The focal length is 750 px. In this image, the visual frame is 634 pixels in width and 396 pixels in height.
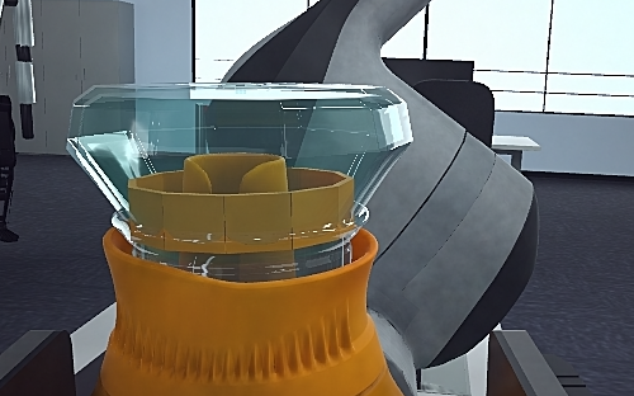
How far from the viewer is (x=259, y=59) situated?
0.35 metres

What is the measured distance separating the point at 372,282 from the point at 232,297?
0.24 metres

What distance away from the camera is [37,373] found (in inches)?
5.44

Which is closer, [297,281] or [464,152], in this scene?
[297,281]

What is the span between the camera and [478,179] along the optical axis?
35.2cm

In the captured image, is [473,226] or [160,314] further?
[473,226]

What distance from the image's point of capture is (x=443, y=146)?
35.4 cm

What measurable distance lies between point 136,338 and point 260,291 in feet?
0.08

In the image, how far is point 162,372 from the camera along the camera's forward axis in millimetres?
126

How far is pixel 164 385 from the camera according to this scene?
126 millimetres

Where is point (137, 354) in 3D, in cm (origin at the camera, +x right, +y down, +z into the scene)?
(-3.1, 2.7, 13.1)

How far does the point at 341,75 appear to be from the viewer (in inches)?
13.77

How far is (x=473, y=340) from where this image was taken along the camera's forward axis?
0.38 metres

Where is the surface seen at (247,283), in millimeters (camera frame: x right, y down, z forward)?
(-11, 14, 125)

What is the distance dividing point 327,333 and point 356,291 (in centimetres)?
1.0

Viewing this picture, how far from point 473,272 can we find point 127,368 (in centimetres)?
24.1

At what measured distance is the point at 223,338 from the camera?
0.409 feet

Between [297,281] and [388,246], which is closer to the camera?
[297,281]

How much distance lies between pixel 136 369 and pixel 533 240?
0.27 m

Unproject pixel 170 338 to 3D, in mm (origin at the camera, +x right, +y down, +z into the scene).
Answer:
(-25, 24, 127)

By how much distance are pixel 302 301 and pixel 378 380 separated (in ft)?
0.09
